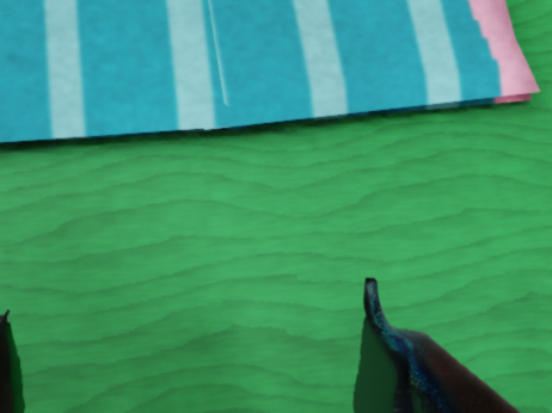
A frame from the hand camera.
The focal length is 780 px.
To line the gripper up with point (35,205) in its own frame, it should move 32 millimeters to the left and 26 millimeters down.
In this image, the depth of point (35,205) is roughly 162 millimeters.
